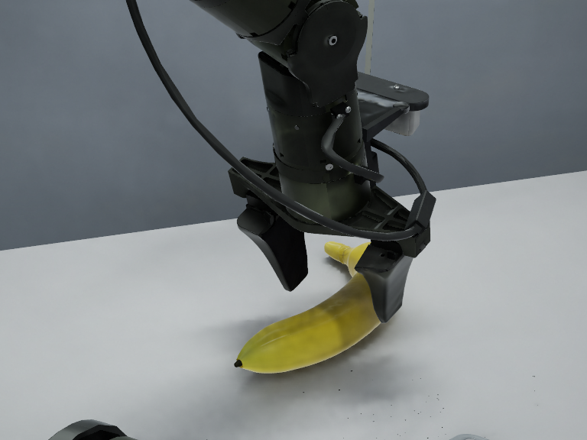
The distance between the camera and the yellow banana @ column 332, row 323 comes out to 113.7 cm.
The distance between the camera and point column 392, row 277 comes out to 108.7 cm.
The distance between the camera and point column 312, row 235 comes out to 130.3 cm.
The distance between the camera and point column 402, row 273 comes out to 110.8 cm.
